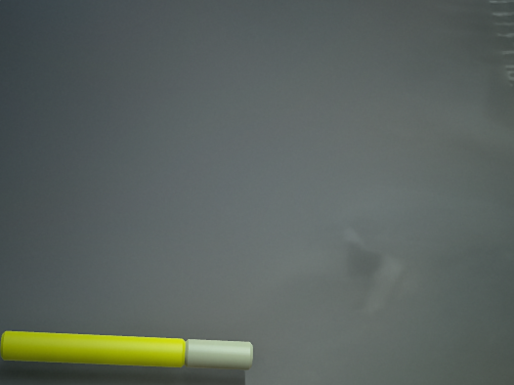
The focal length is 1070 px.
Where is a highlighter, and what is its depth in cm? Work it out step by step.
Position in the image: (131, 356)
Endpoints: (1, 345), (252, 356)
Apparent size = √((252 − 1)² + (356 − 345)²) = 251 px
Actual size ≈ 12.7 cm
Depth = focal length × actual size / apparent size = 1070 × 12.7 / 251 = 54.1 cm
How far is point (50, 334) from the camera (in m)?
0.54
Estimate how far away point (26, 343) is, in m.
0.54
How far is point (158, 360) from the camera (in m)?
0.55
